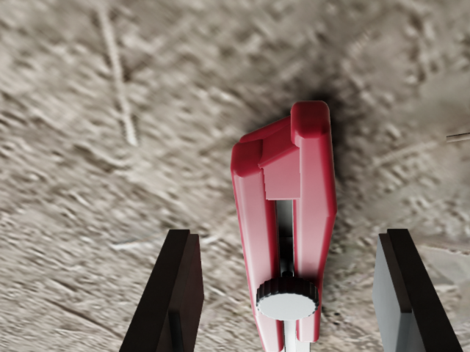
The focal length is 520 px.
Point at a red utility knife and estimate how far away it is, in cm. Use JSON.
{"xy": [283, 177], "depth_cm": 16.0}
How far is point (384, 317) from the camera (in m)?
0.16
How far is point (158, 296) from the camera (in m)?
0.14
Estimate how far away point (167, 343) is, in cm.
13.6
